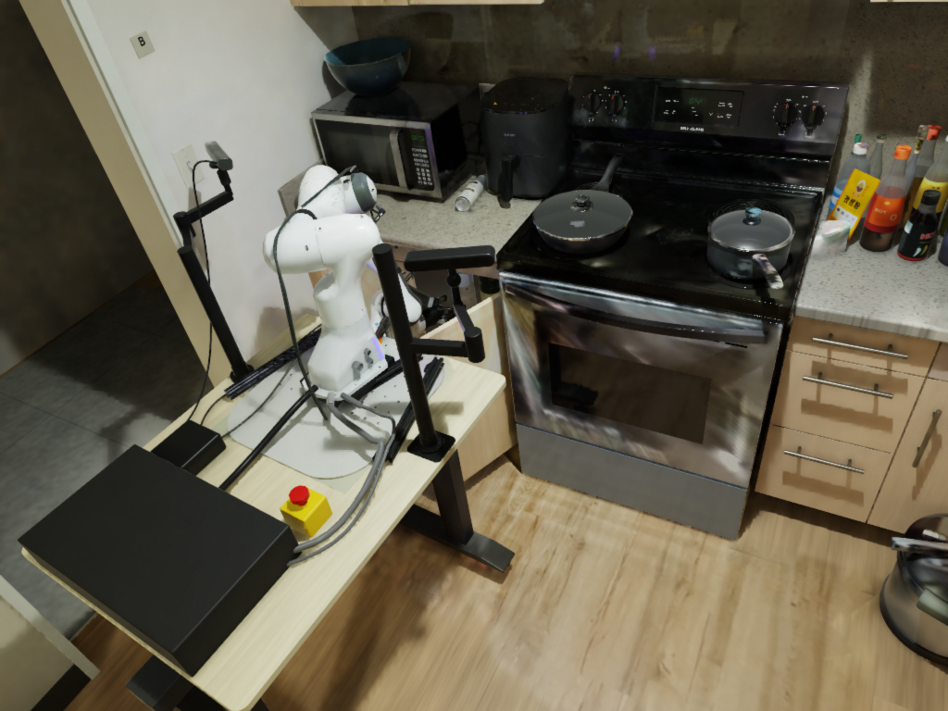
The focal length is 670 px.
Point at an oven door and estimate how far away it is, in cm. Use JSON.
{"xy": [569, 378], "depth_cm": 198.7}
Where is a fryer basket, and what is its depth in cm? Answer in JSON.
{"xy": [550, 165], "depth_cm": 209.4}
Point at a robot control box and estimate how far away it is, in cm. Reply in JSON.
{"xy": [189, 588], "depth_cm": 118.6}
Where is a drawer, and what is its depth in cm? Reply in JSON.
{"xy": [842, 493], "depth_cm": 195.0}
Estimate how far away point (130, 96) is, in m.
1.728
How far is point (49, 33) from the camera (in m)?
1.626
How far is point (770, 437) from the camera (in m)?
1.945
